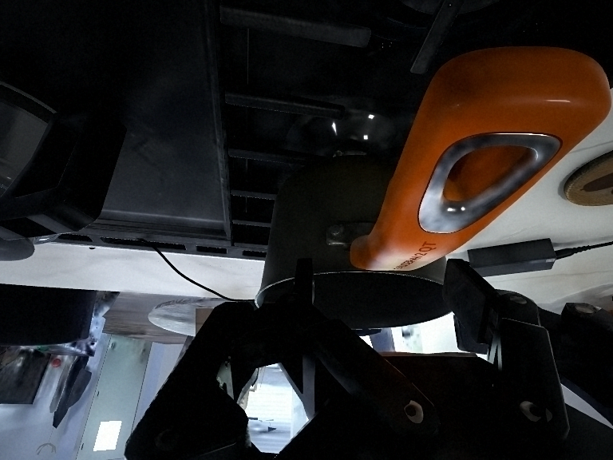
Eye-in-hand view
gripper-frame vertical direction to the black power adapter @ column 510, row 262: down
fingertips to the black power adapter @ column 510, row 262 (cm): 40.4
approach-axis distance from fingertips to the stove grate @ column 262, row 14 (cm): 5.9
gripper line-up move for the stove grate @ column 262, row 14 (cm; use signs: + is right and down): -6.0, -12.8
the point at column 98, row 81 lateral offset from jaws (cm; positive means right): -17.7
